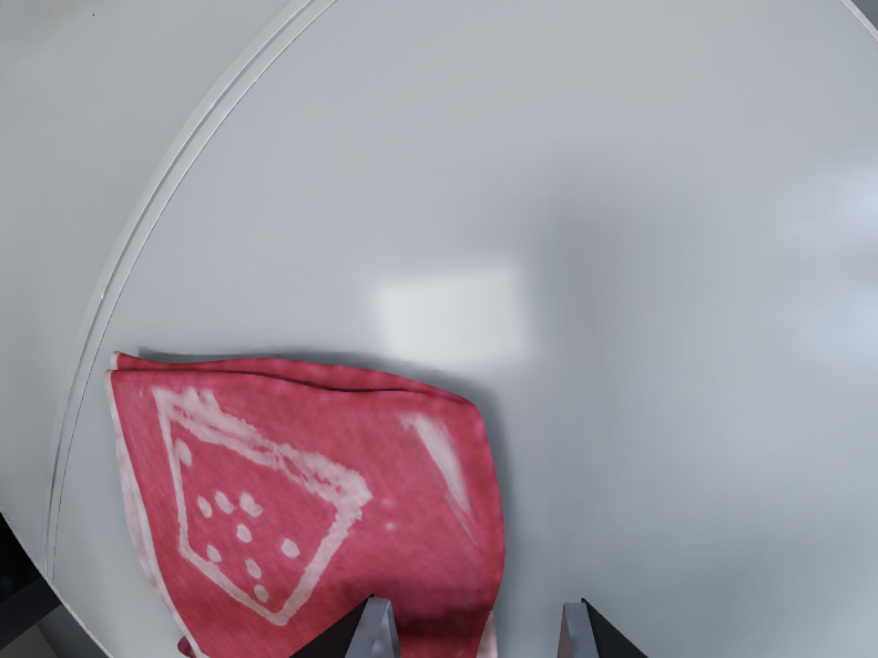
Along the gripper's pointing direction, how far is the fingertip plane from the red cloth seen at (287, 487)?
Answer: 0.6 centimeters
Please report the left/right offset of the red cloth from the gripper.
Answer: 5.4 centimeters to the left
Does the end effector need a leftward or rightward shift to align with pixel (595, 369)?
Answer: right
would 5 centimeters of forward travel leave the gripper short of pixel (595, 369)
(Y/N)
Answer: N
Approach-axis distance from fingertips to pixel (595, 50), please.
Answer: 3.0 centimeters
how far pixel (438, 544) from gripper fingers
Answer: 3.1 centimeters
